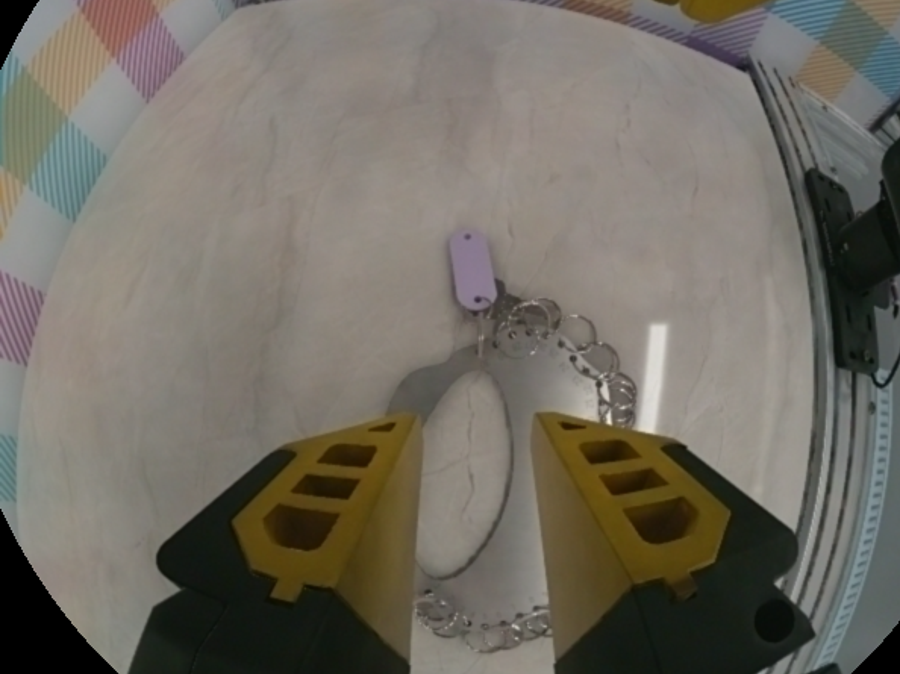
* **fingers to the spot at pixel 178,293 forward along the gripper's pointing direction (millimetres):** 110
* **the grey metal plate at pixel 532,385 sideways distance from gripper (millimetres; count left as positive):** -28
* **fingertip move to the spot at pixel 155,444 (millimetres; count left and up and forward as positive):** [+214, -85, +38]
* **depth to the grey metal plate (millimetres):** 180
* **hand lateral shift for the spot at pixel 178,293 (millimetres; use signs: + is left):** +208
